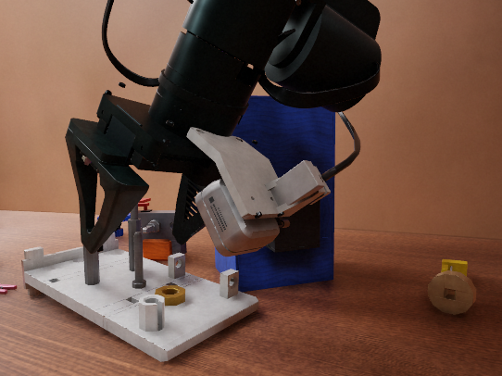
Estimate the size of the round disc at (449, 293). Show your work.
Actual size ≈ 3.7 cm
Opposite edges: (437, 307), (467, 276)
Size in the image = sqrt((467 - 437)^2 + (307 - 276)^2) = 43 px
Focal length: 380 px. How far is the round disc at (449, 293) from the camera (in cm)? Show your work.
Depth = focal length * actual size / size in the image = 380 * 3.7 / 43 = 32.7 cm
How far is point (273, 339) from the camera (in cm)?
30.5
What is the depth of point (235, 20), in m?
0.21
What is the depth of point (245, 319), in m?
0.34
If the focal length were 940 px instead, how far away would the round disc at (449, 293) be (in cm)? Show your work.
Depth = focal length * actual size / size in the image = 940 * 3.7 / 43 = 80.9 cm
